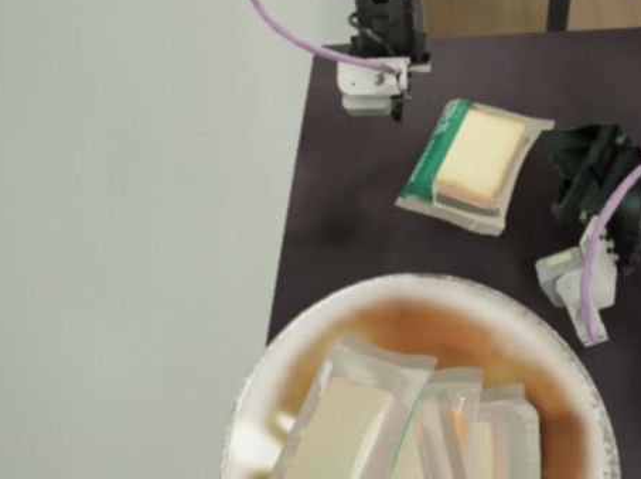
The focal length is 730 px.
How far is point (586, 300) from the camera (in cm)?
54.1
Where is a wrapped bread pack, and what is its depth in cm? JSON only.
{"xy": [478, 157], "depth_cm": 75.8}
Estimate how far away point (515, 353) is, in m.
0.599
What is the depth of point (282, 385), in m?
0.602
